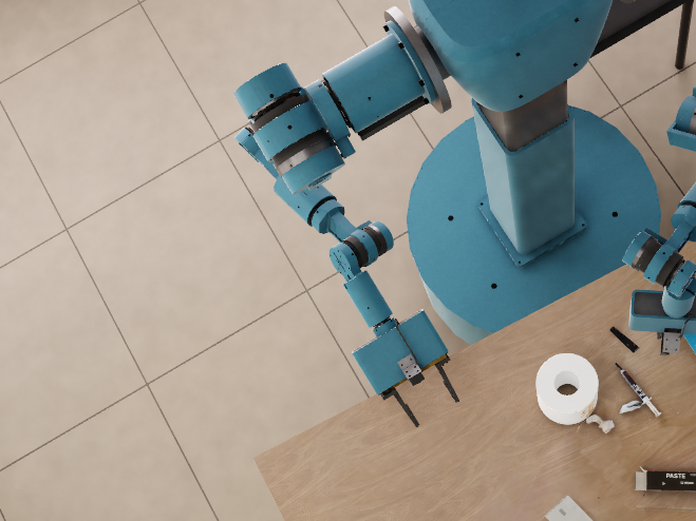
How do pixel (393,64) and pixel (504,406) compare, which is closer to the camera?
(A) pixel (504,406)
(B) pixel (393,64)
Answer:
(B) pixel (393,64)
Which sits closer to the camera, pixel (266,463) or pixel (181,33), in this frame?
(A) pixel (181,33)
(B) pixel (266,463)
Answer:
(B) pixel (266,463)
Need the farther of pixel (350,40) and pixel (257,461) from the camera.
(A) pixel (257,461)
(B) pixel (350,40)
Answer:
(B) pixel (350,40)
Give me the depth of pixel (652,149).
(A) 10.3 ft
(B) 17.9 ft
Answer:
(A) 10.3 ft
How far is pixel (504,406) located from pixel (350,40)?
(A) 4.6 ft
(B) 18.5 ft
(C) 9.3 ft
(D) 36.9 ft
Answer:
(A) 4.6 ft
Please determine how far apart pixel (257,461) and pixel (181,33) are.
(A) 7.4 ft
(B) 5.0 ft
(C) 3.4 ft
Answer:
(B) 5.0 ft
